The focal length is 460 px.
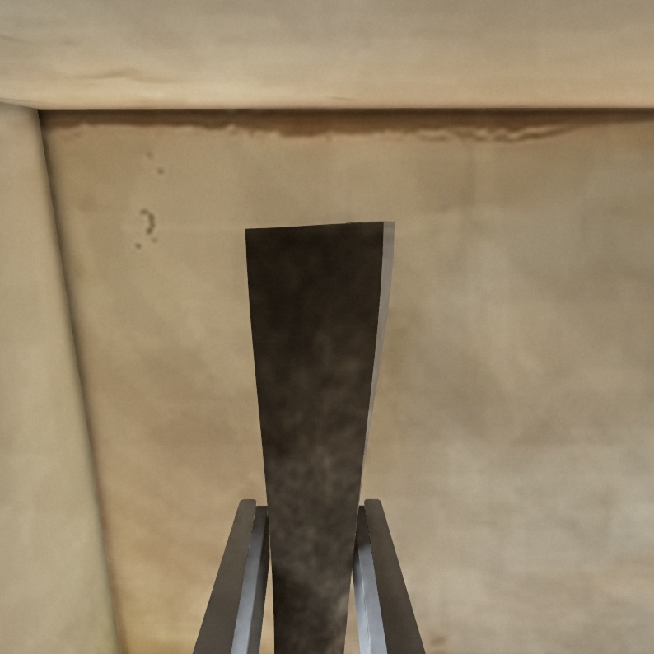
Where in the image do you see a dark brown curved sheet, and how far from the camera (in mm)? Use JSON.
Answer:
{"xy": [301, 340], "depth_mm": 87}

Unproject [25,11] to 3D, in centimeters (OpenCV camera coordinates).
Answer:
(-4.7, -4.9, 6.8)

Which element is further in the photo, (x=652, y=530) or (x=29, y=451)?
(x=652, y=530)

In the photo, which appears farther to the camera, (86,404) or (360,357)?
(86,404)

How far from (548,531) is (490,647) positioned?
0.09 metres

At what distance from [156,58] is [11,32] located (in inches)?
1.16

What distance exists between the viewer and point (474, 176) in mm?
208

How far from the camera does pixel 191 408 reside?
0.24 m

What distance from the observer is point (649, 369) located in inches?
9.51

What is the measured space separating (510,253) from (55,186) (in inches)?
8.40

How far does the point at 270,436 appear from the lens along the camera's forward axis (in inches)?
3.80

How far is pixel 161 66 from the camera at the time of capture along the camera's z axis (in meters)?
0.11

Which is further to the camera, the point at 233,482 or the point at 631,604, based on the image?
the point at 631,604

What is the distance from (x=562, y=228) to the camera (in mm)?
217

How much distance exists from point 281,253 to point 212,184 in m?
0.14

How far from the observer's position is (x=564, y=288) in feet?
0.74

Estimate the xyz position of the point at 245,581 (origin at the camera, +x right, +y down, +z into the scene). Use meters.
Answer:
(-0.017, 0.053, 0.097)

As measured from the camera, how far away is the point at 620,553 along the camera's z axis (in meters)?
0.28
